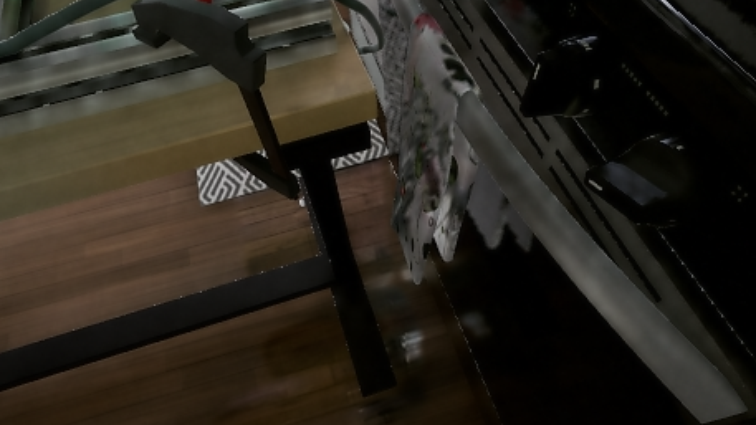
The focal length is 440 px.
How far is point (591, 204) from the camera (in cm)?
33.3
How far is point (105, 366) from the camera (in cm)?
108.5
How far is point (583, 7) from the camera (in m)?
0.284
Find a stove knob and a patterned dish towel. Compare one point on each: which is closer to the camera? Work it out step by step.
Stove knob: at (665, 171), depth ≈ 23.7 cm
Patterned dish towel: at (416, 215), depth ≈ 57.4 cm
Compare the depths: 23.7 < 57.4
Answer: stove knob
